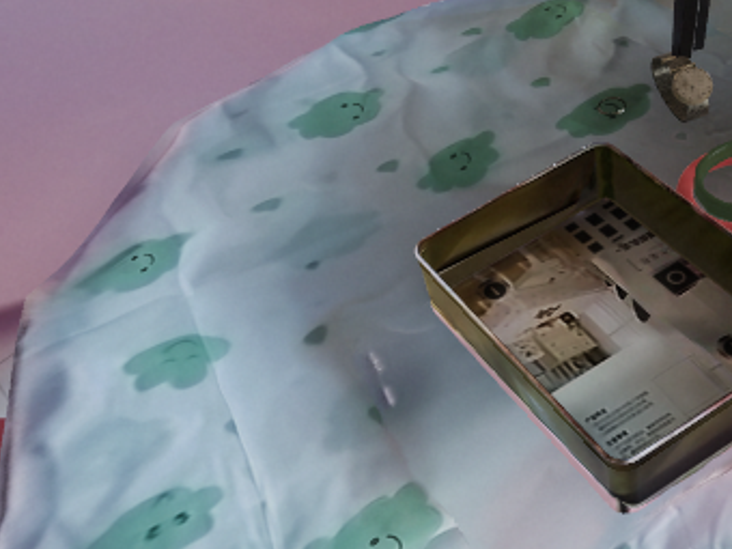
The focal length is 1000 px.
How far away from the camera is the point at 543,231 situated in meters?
0.654

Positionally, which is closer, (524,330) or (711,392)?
(711,392)

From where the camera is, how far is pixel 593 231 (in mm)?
640

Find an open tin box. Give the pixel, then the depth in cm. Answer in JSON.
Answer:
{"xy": [606, 175], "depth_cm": 64.6}

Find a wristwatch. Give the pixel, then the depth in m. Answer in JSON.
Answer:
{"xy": [694, 89], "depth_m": 0.667}

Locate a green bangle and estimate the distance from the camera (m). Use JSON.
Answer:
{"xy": [730, 149], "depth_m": 0.635}

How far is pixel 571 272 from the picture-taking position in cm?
61.9

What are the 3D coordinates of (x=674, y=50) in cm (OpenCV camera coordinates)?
(18.5, -13.3, 59.2)

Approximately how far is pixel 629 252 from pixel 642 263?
0.013 meters

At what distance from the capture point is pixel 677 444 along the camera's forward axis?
0.481 meters

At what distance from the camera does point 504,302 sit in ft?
2.016

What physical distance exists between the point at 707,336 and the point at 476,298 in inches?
5.57

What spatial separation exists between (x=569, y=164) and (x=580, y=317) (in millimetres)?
103

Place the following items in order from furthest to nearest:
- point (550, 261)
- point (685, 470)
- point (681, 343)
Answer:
point (550, 261) > point (681, 343) > point (685, 470)

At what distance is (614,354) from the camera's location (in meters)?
0.568

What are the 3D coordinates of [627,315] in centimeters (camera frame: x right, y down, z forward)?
(15.6, 2.4, 58.5)

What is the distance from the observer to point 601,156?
636 millimetres

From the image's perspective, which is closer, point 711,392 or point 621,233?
point 711,392

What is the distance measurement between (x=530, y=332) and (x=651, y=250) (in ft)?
0.318

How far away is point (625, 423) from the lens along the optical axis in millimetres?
534
